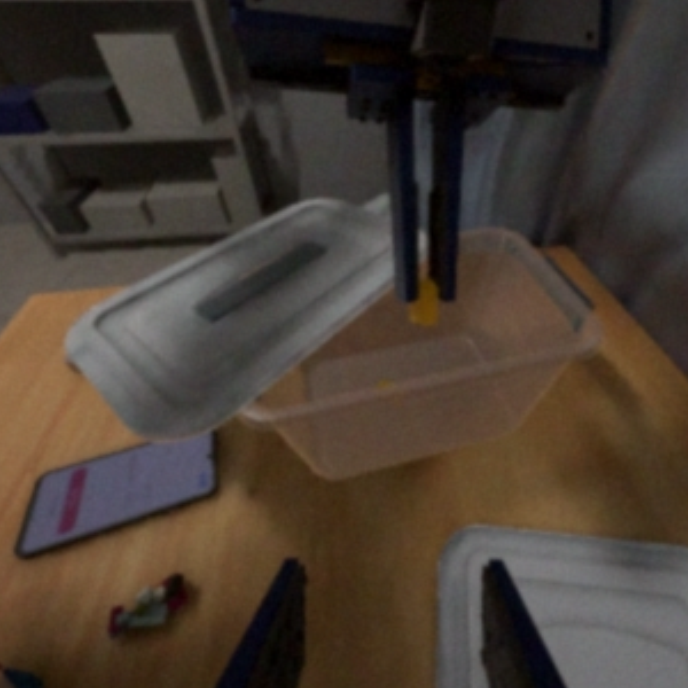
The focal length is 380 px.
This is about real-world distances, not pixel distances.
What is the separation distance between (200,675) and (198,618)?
0.036m

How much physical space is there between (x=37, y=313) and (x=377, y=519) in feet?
1.914

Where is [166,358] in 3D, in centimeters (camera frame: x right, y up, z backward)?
(-12.4, -0.5, -31.7)

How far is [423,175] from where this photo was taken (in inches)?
39.16

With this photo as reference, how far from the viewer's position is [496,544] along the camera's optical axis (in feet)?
1.138

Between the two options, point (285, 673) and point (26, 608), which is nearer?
point (285, 673)

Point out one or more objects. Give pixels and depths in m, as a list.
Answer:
- box lid [196, 313]: 0.351 m
- phone [67, 514]: 0.420 m

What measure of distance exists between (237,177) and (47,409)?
1563 mm

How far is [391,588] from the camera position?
343 millimetres

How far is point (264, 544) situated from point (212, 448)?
0.115 meters

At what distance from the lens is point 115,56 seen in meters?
1.480

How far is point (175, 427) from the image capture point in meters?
0.269

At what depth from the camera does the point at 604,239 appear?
20.65 inches

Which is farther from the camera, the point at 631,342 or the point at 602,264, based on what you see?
the point at 602,264

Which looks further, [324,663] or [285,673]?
[324,663]

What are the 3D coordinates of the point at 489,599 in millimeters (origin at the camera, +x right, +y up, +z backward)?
(38, -60, -93)

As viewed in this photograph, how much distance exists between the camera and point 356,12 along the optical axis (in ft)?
0.426

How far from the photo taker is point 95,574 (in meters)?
0.392
